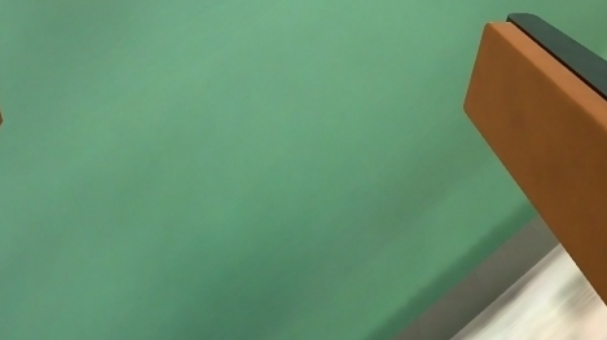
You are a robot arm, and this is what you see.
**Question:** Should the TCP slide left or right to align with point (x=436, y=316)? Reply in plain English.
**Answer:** Point (x=436, y=316) lies to the gripper's right.

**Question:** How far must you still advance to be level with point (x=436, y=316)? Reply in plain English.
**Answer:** Projected onto the approach axis, the distance from the fingertips to point (x=436, y=316) comes to 3.7 centimeters.

